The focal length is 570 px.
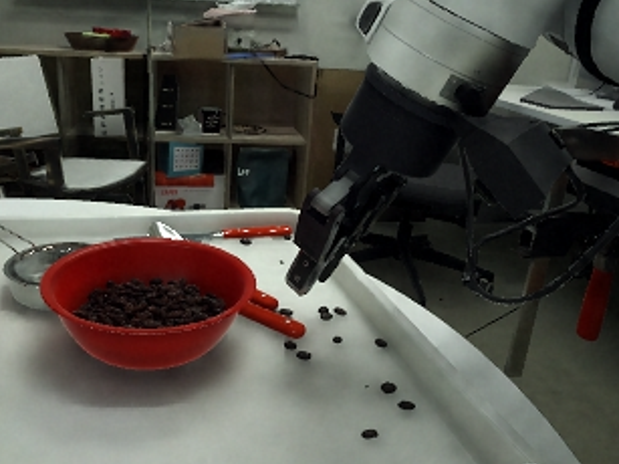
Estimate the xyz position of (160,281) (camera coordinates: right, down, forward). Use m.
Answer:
(-0.132, 0.044, 0.494)

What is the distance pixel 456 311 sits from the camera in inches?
84.53

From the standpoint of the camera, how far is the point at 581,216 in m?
0.565

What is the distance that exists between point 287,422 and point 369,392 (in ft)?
0.239

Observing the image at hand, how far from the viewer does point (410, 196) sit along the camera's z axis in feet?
6.618

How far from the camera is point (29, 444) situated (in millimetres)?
335

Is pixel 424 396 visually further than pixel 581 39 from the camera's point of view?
Yes

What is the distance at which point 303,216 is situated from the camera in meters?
0.385

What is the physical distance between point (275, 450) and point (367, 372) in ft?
0.382

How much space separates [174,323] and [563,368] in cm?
171.6

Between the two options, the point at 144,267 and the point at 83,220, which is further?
the point at 83,220

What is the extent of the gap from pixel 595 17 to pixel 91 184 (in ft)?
5.170

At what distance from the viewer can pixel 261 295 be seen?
0.524m

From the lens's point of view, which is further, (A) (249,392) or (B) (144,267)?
(B) (144,267)

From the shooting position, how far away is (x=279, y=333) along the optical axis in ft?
1.600

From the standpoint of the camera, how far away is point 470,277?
489 mm

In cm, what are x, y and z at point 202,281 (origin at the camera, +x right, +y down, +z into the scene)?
(-9.5, 4.4, 50.0)
